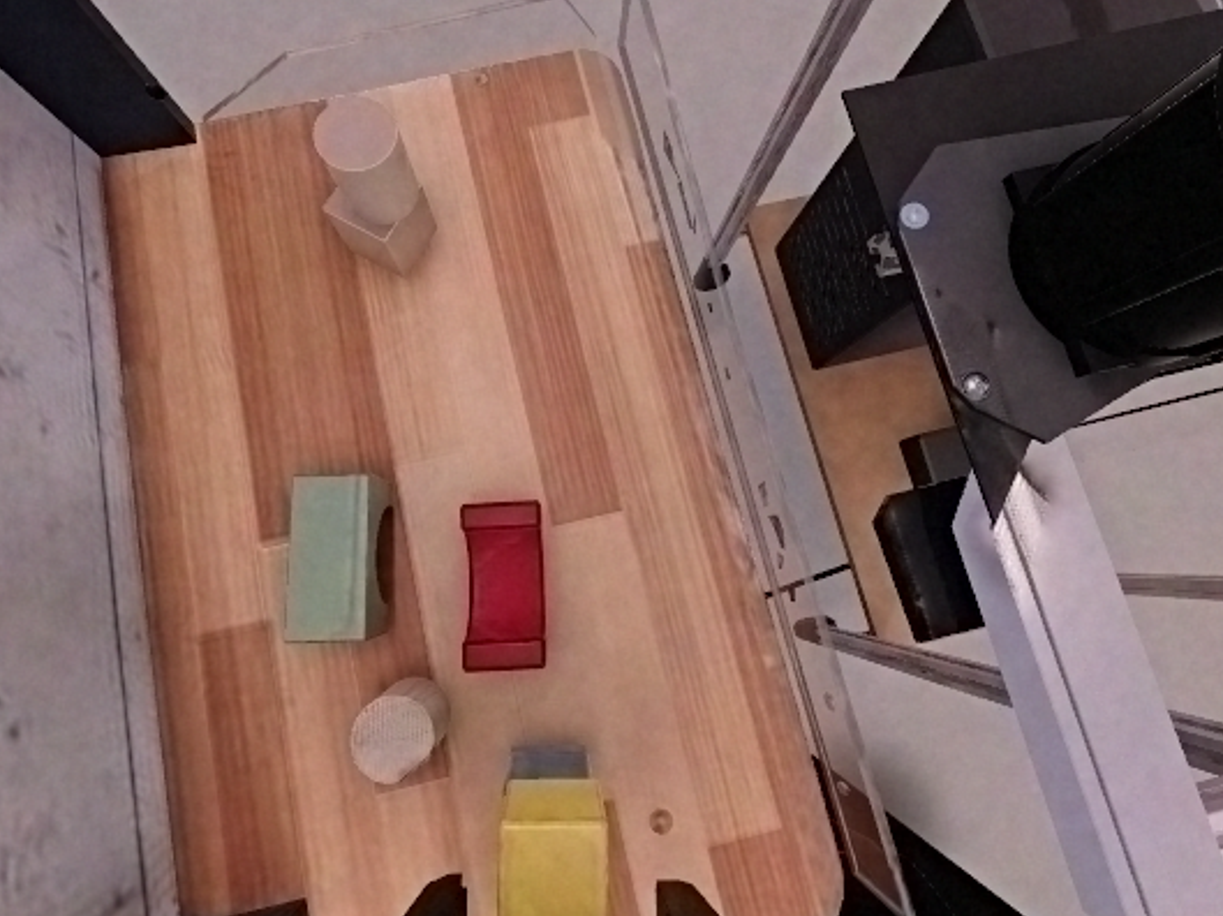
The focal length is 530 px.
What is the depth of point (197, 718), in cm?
20.9
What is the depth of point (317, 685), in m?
0.211
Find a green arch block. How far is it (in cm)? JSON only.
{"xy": [341, 563], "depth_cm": 19.0}
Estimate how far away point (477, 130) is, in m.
0.251
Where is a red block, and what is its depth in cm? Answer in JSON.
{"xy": [502, 623], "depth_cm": 19.9}
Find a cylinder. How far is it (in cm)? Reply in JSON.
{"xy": [412, 722], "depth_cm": 18.1}
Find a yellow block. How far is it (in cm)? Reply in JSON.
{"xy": [532, 829], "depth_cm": 13.7}
